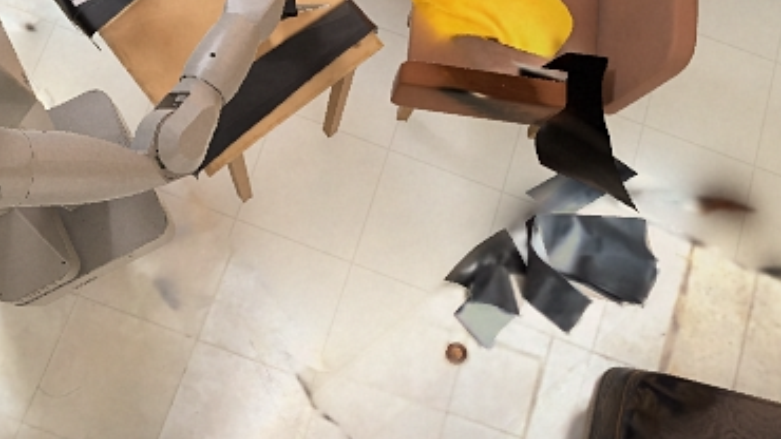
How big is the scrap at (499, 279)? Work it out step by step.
True size ≈ 23.5 cm
Endpoints: (470, 250), (523, 302)
Size in the image = sqrt((523 - 470)^2 + (302 - 250)^2) = 74 px
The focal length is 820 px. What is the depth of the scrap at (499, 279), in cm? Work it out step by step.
Depth = focal length * true size / size in the image = 820 * 23.5 / 74 = 260.4 cm
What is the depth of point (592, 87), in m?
2.083
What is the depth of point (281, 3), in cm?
158.8
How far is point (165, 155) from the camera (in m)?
1.369
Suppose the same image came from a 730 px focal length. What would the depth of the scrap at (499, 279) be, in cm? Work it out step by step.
Depth = focal length * true size / size in the image = 730 * 23.5 / 74 = 231.8 cm
